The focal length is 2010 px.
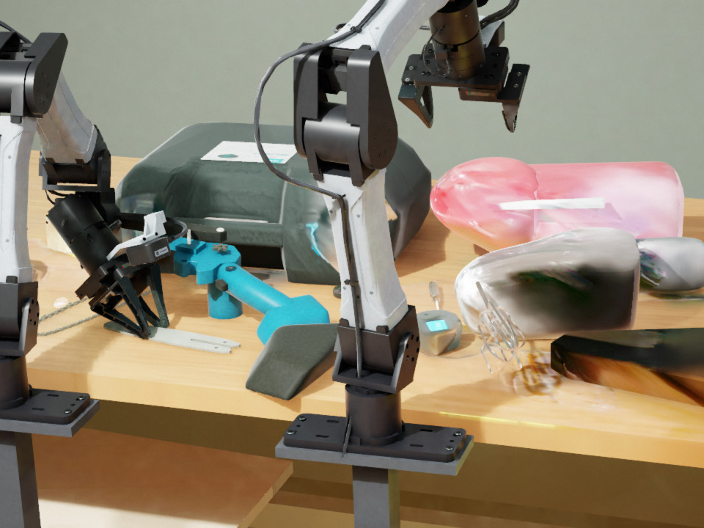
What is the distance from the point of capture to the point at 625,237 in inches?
100.77

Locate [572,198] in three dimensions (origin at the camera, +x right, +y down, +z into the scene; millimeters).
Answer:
(295, -88, 2683)

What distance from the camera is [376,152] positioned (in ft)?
6.815

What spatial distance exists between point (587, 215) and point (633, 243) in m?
0.157

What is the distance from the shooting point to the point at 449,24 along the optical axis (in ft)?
7.383

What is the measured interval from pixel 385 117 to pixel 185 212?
2.441 ft

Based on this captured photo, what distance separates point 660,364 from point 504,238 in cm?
40.4

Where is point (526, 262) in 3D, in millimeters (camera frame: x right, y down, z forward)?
(217, -1, 2495)

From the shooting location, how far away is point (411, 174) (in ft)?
9.326

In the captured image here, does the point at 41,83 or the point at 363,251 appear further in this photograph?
the point at 41,83

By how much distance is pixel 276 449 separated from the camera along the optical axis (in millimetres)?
2261

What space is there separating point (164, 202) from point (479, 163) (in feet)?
1.422

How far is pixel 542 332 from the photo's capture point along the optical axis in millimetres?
2505

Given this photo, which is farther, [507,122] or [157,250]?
[157,250]

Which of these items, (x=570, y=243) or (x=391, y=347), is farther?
(x=570, y=243)

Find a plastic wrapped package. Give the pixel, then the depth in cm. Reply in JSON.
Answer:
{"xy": [521, 282], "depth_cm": 247.5}

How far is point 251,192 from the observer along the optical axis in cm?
276.0

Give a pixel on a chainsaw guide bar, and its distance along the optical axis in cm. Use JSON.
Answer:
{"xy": [200, 345], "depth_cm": 253.7}

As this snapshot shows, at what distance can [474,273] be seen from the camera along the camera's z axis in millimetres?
2515
